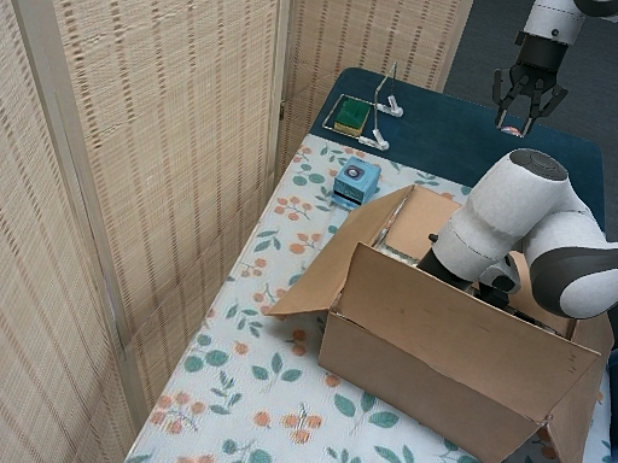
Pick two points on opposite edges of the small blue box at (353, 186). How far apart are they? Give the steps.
Real size ≈ 10.6 cm
Edges: (345, 207), (364, 161)
Apparent size = √((364 − 345)² + (207 − 161)²) = 50 px
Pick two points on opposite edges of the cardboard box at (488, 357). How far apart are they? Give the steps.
Real size ≈ 50.9 cm
Edges: (329, 240), (589, 431)
Apparent size = √((589 − 329)² + (431 − 240)²) = 323 px
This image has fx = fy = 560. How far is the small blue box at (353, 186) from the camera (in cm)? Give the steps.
Depth = focal length × real size ÷ apparent size = 560 × 10.6 ÷ 50 = 118.7 cm
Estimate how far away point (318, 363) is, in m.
0.954
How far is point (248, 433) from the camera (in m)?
0.871
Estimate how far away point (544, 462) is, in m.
0.897
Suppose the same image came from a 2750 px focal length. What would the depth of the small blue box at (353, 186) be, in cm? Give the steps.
Depth = focal length × real size ÷ apparent size = 2750 × 10.6 ÷ 50 = 583.0 cm
